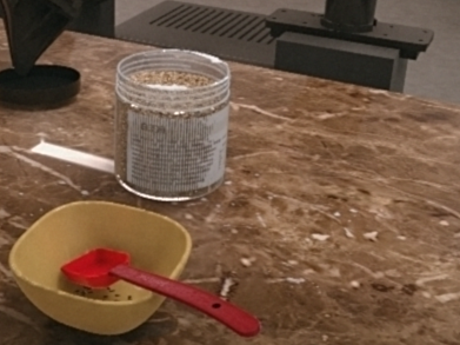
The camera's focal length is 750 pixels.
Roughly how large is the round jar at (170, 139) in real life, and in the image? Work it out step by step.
Physical size ≈ 12.1 cm
Edges: (168, 200), (174, 49)
Size in pixels = √((174 - 168)² + (200 - 49)²) = 151 px
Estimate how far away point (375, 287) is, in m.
0.456
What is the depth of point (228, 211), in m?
0.535
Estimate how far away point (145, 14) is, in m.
1.323
